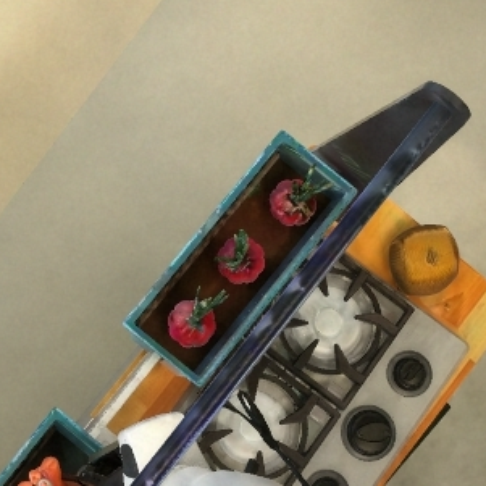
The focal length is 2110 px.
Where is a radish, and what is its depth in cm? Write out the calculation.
Position in the image: (294, 210)
Endpoints: (286, 181), (315, 209)
Apparent size = √((315 − 286)² + (209 − 181)²) = 40 px
Actual size ≈ 4.1 cm
Distance = focal length × actual size / apparent size = 2110 × 4.1 / 40 = 216.3 cm
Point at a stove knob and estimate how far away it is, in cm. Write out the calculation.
Position in the image: (373, 431)
Endpoints: (369, 410), (369, 456)
Apparent size = 456 − 410 = 46 px
Actual size ≈ 4.9 cm
Distance = focal length × actual size / apparent size = 2110 × 4.9 / 46 = 224.8 cm
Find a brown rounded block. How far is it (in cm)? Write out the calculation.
Position in the image: (412, 251)
Endpoints: (424, 224), (424, 295)
Apparent size = 295 − 224 = 71 px
Actual size ≈ 7.6 cm
Distance = focal length × actual size / apparent size = 2110 × 7.6 / 71 = 225.9 cm
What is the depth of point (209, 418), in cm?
174.8
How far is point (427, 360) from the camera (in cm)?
228.1
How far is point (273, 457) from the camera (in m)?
2.240
